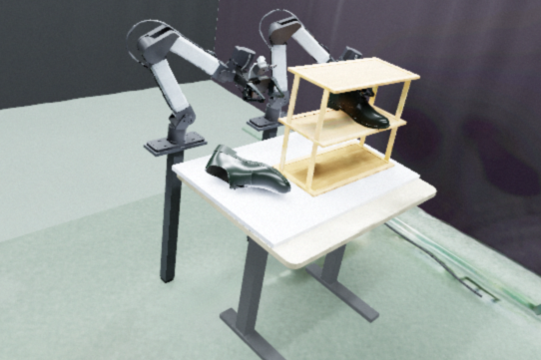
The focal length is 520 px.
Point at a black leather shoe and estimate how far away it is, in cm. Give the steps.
Position in the image: (232, 172)
Endpoints: (209, 159), (285, 193)
Apparent size = √((285 − 209)² + (193 − 159)²) = 83 px
Real size ≈ 27.2 cm
Depth = focal length × real size / apparent size = 520 × 27.2 / 83 = 170.4 cm
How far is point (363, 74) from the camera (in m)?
1.85
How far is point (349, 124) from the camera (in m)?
1.91
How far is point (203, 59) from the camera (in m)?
1.75
